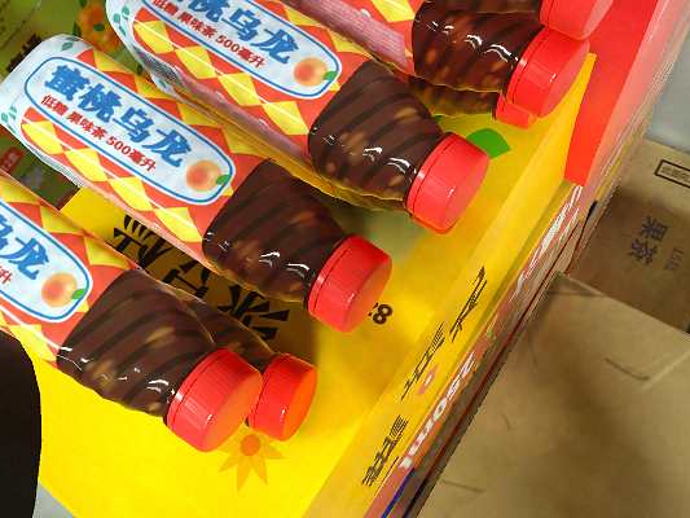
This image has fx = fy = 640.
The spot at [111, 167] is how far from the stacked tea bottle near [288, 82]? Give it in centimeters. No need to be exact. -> About 9cm.
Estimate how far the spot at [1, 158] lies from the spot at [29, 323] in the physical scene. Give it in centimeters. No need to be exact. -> About 91cm.
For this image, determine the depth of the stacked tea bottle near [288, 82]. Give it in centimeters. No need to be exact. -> About 28cm.
